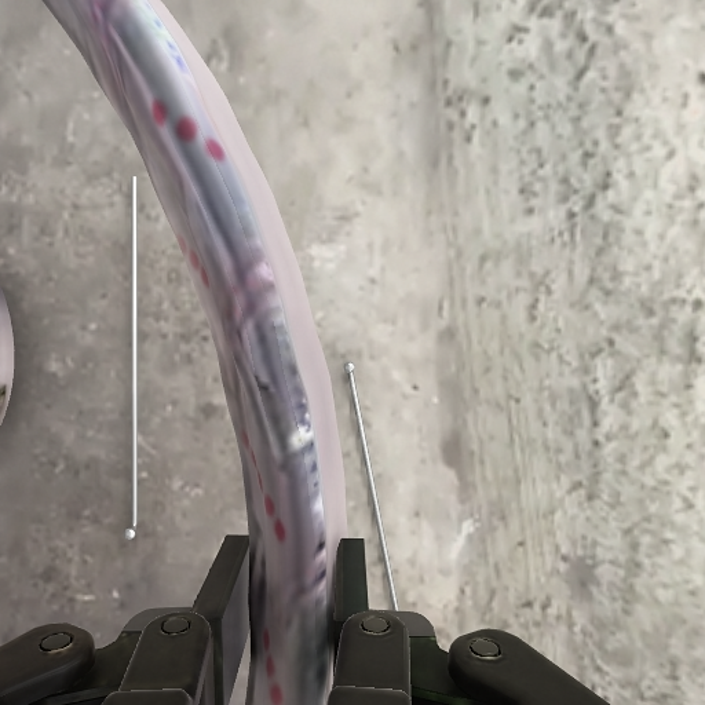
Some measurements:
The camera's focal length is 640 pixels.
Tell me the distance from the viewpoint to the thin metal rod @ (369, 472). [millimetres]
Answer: 290 mm
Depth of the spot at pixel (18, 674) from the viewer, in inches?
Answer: 3.8 in
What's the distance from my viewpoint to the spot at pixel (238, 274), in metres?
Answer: 0.117 m
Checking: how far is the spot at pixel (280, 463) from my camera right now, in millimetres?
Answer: 120 mm
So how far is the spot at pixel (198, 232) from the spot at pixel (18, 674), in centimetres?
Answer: 7.8 cm
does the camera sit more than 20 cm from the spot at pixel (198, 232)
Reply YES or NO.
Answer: NO
